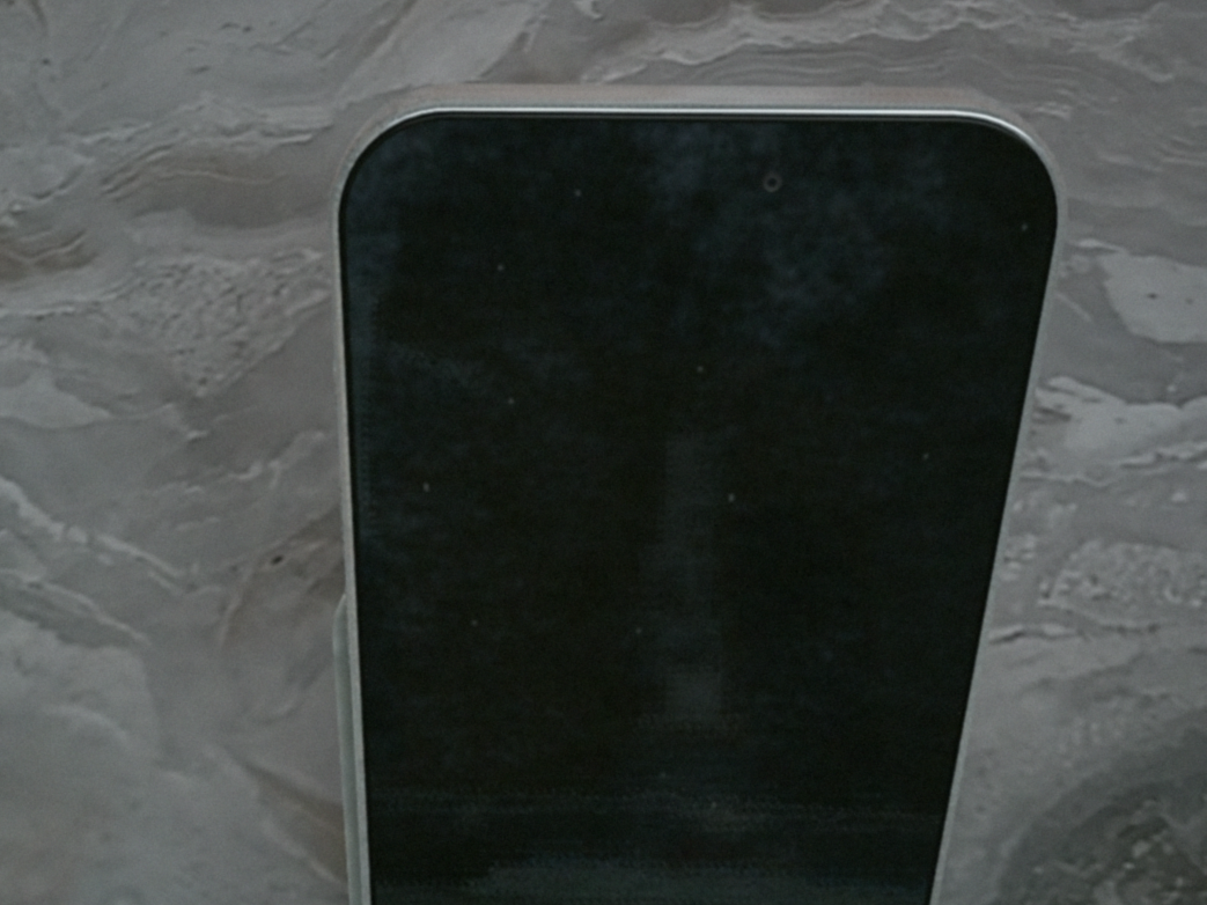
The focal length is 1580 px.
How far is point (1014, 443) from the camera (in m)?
0.162
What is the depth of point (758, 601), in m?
0.174
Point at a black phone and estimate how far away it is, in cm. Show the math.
Pixel: (654, 394)
Opposite edges: (347, 633), (988, 638)
Size in pixels = √((988 − 347)² + (638 − 633)²) = 641 px
Real size ≈ 7.1 cm
Depth = focal length × real size ÷ size in pixels = 1580 × 7.1 ÷ 641 = 17.5 cm
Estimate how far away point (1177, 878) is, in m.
0.250
